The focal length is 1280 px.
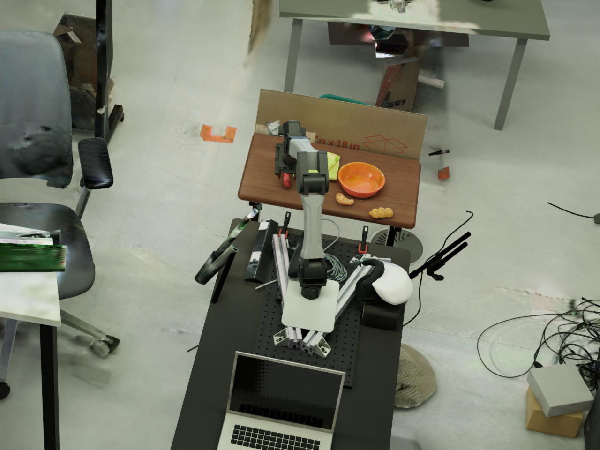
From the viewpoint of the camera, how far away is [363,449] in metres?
3.623

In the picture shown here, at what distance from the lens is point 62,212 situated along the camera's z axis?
4.495 metres

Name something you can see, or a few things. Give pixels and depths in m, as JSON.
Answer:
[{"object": "orange bowl", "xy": [363, 183], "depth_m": 4.416}, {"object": "headset", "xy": [387, 277], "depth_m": 3.936}, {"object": "stacked boxes", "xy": [557, 412], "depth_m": 4.587}, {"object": "long angled strip", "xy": [263, 235], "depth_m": 4.199}, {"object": "green book", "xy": [53, 253], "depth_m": 3.931}]

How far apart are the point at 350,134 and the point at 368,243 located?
48.3cm

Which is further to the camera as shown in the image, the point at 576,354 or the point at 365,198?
the point at 576,354

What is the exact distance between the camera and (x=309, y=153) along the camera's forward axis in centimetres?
390.2

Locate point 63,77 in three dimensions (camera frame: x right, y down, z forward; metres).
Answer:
(-0.799, -0.497, 4.331)

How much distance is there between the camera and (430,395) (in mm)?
4743

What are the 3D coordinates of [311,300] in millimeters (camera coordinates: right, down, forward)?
(35, 233, 3948)

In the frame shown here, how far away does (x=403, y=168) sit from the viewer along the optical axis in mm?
4506

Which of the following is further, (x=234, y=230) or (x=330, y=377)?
(x=234, y=230)

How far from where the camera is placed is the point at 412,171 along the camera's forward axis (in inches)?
177.04

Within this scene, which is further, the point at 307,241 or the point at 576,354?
the point at 576,354

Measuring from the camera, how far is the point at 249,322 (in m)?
3.927

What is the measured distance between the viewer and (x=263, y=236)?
13.771ft

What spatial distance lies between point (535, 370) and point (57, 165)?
186.6 centimetres

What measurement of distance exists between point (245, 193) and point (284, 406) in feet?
3.101

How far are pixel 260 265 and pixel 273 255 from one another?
6.2cm
